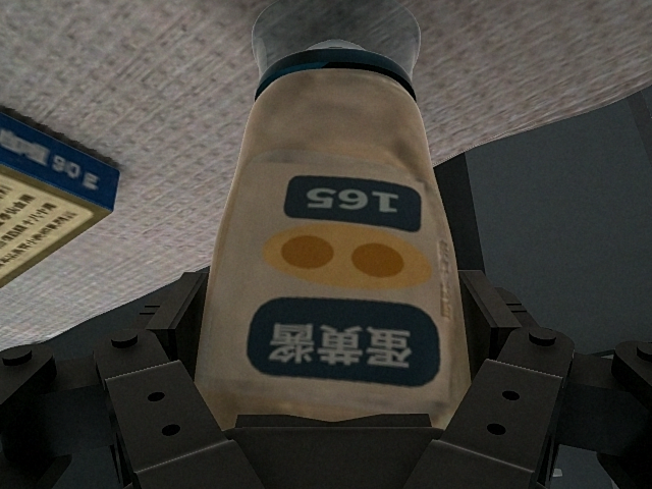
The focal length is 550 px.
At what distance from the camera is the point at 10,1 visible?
7.12 inches

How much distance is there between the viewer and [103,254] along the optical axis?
1.132 feet

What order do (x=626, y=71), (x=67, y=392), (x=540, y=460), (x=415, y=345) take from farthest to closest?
(x=626, y=71) > (x=415, y=345) > (x=67, y=392) > (x=540, y=460)

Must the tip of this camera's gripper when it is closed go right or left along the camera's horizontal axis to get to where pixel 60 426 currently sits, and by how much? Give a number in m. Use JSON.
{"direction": "left", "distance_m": 0.052}

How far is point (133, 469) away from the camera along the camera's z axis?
0.07 meters

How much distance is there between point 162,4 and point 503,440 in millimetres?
173

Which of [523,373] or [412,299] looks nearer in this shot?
[523,373]

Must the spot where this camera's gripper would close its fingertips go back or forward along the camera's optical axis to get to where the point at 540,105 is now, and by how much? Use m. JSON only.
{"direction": "forward", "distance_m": 0.075}

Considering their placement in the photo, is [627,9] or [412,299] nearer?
[412,299]

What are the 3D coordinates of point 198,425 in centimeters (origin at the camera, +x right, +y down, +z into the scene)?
(-1.8, 2.5, 7.5)

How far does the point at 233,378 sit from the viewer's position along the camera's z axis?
121 millimetres

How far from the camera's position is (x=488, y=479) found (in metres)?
0.06

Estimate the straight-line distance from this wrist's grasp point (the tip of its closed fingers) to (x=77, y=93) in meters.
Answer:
0.14

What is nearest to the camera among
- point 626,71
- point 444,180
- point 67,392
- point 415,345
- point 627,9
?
point 67,392

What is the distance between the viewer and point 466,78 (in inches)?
8.53

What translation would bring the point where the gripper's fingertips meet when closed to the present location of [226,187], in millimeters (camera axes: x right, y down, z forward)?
(-53, -46, 128)

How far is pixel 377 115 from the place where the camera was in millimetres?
152

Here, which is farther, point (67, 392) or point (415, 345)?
point (415, 345)

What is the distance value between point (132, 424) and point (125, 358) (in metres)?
0.03

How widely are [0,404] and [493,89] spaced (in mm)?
200

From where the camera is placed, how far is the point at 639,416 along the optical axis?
10.0 cm

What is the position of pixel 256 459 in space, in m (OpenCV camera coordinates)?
(-0.010, 0.031, 0.077)

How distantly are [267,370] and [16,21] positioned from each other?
0.16 metres

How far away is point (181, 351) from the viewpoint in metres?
0.12

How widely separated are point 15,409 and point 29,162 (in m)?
0.16

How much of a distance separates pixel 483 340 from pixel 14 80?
7.86 inches

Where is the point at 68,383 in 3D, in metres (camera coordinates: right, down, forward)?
(-0.049, 0.026, 0.104)
